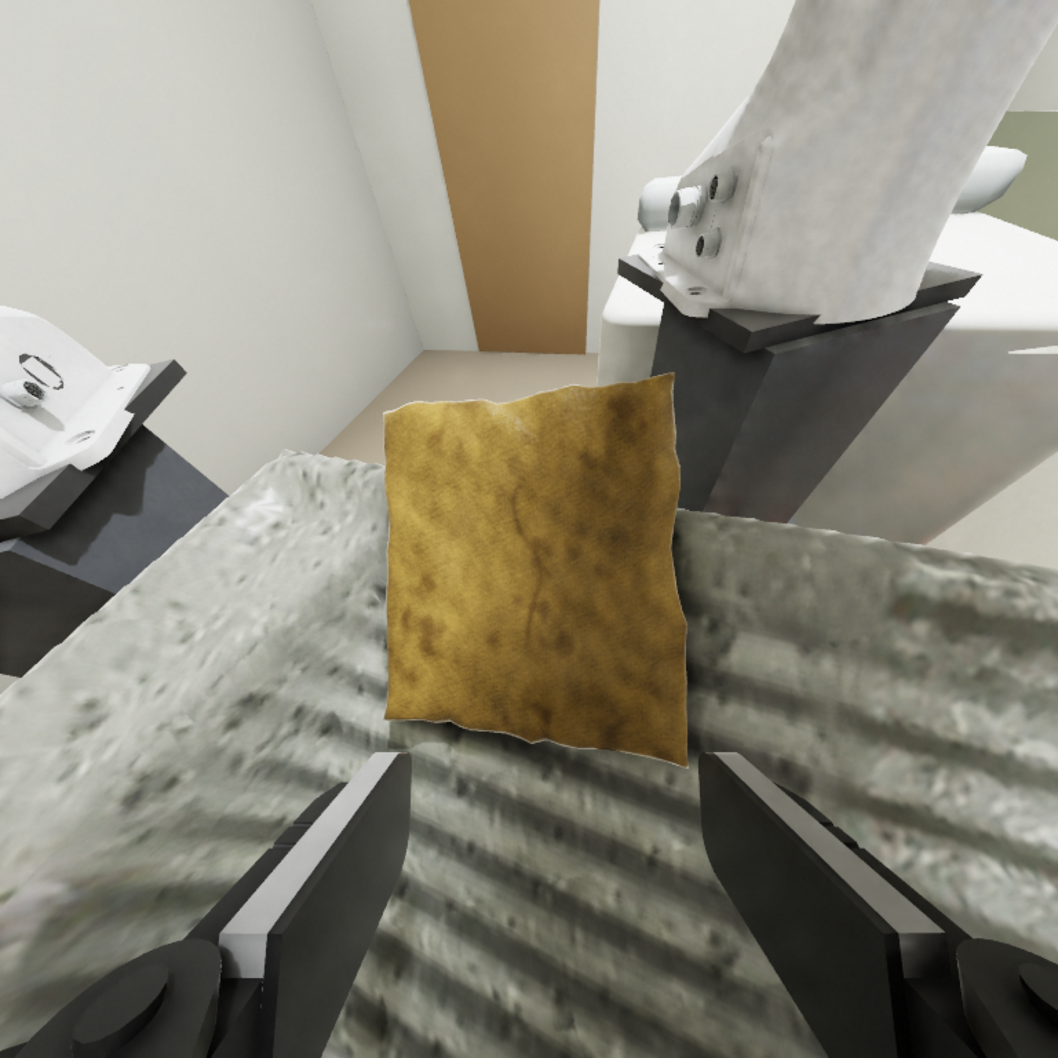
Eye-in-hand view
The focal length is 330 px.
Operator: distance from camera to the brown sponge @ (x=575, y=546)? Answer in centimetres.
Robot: 11.8
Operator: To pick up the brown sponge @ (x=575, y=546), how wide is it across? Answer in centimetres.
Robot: 11.1
